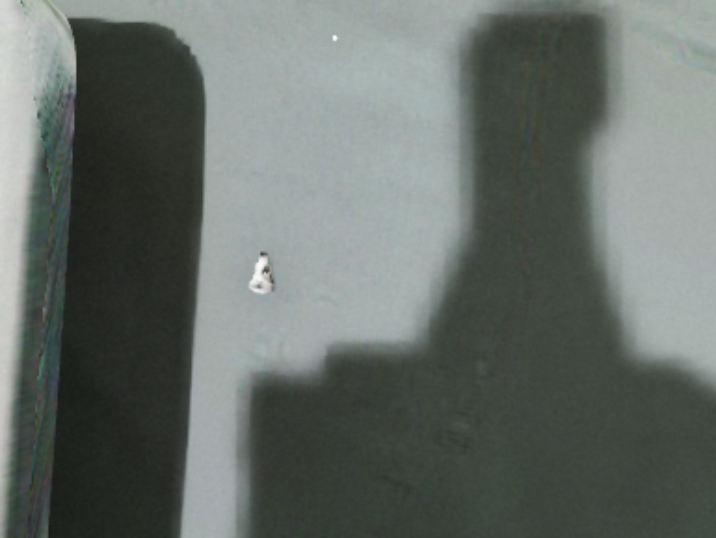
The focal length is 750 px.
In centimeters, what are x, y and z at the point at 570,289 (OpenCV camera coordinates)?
(4.3, 0.4, 15.6)

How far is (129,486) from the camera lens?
0.158 m

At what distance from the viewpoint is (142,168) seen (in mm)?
167

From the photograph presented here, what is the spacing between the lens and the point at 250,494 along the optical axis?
0.155 meters

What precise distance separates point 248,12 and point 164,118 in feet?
0.102

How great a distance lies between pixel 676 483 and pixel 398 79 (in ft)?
0.327

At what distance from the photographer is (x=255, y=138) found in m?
0.166

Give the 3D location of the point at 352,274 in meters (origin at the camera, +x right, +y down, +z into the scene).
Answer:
(-0.001, 0.001, 0.160)

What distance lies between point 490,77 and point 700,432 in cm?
8.4

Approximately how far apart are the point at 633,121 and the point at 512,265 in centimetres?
3.9

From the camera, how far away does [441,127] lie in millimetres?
162

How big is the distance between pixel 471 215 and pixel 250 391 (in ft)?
0.197

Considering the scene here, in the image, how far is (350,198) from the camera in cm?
16.2

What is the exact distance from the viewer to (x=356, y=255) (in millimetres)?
160

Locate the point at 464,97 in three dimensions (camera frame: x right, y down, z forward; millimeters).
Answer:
(23, -37, 163)

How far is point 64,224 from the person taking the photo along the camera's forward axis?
0.109 metres

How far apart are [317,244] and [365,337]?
23 mm

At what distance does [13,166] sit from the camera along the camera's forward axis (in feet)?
0.336
